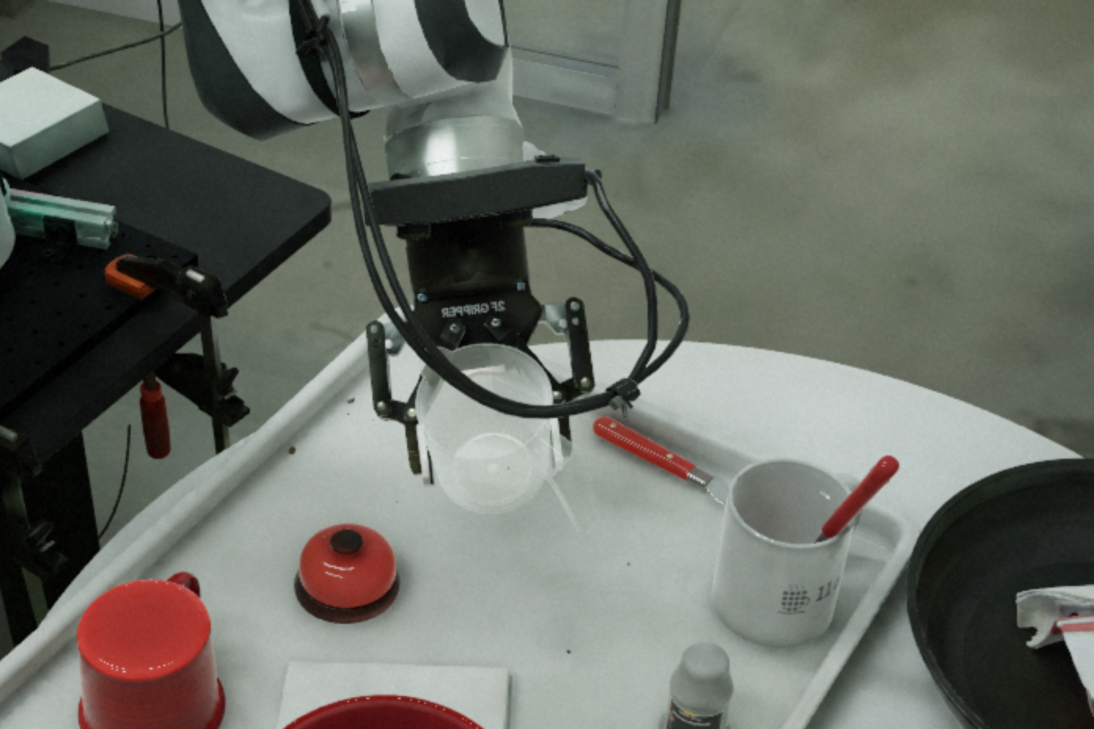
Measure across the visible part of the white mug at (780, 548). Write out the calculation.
True size ≈ 12.6 cm
Edges: (754, 643), (806, 460)
Apparent size = √((806 − 754)² + (643 − 460)²) = 190 px
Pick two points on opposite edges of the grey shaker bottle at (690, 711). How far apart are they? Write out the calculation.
True size ≈ 3.8 cm
Edges: (666, 707), (727, 718)
Apparent size = √((727 − 666)² + (718 − 707)²) = 62 px
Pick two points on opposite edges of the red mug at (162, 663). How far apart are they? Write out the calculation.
True size ≈ 8.1 cm
Edges: (78, 663), (214, 663)
Apparent size = 214 − 78 = 136 px
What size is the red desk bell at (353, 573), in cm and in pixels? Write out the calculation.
True size ≈ 6.8 cm
Edges: (297, 573), (398, 573)
Apparent size = 398 − 297 = 101 px
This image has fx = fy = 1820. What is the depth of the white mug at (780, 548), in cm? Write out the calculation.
Distance = focal length × true size / apparent size = 1820 × 12.6 / 190 = 120.7 cm
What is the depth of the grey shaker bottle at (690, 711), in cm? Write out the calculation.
Distance = focal length × true size / apparent size = 1820 × 3.8 / 62 = 111.5 cm
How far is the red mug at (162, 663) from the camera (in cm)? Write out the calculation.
Distance = focal length × true size / apparent size = 1820 × 8.1 / 136 = 108.4 cm
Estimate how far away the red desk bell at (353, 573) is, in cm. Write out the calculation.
Distance = focal length × true size / apparent size = 1820 × 6.8 / 101 = 122.5 cm
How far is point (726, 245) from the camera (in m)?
2.78
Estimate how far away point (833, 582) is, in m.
1.18
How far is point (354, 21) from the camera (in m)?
1.04
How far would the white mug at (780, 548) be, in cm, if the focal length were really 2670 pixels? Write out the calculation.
Distance = focal length × true size / apparent size = 2670 × 12.6 / 190 = 177.1 cm
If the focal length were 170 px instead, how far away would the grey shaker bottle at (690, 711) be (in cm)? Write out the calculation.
Distance = focal length × true size / apparent size = 170 × 3.8 / 62 = 10.4 cm
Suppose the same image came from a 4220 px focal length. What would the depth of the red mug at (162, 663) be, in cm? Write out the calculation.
Distance = focal length × true size / apparent size = 4220 × 8.1 / 136 = 251.3 cm
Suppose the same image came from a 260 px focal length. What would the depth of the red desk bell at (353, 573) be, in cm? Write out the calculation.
Distance = focal length × true size / apparent size = 260 × 6.8 / 101 = 17.5 cm
